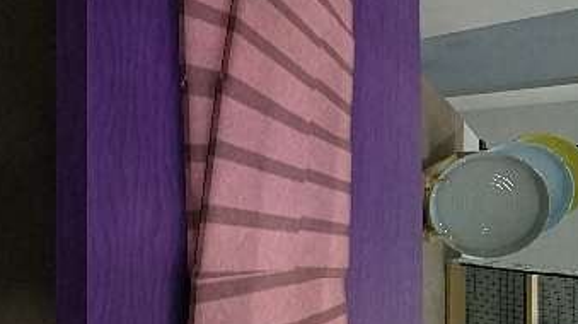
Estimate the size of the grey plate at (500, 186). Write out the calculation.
Actual size ~ 18.4 cm
Edge pixels: (489, 151), (489, 259)
Size in the image = 259 - 151 = 108 px
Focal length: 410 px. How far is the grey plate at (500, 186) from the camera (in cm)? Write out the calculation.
Depth = focal length * actual size / size in the image = 410 * 18.4 / 108 = 69.9 cm
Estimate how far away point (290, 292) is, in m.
0.206
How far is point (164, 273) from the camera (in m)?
0.154
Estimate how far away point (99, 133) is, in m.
0.133
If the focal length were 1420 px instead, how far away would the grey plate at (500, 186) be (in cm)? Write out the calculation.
Depth = focal length * actual size / size in the image = 1420 * 18.4 / 108 = 241.9 cm
